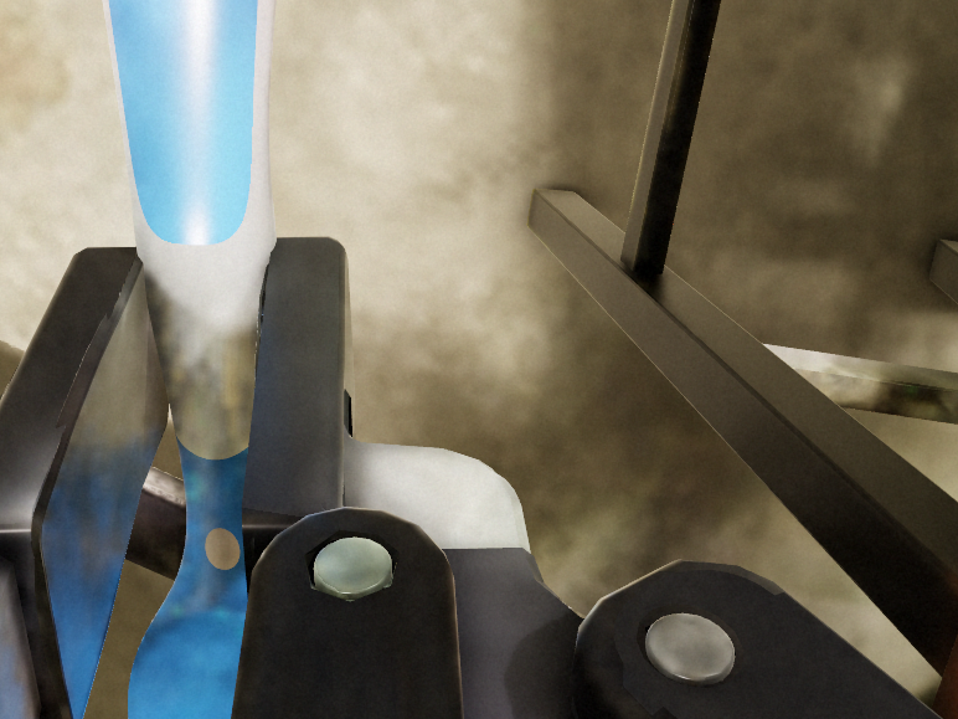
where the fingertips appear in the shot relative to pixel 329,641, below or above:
above
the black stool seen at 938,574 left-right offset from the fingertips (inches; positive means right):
+8.0
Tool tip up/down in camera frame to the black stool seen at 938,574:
down
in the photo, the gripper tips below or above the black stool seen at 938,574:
above
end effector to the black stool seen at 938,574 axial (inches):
7.6
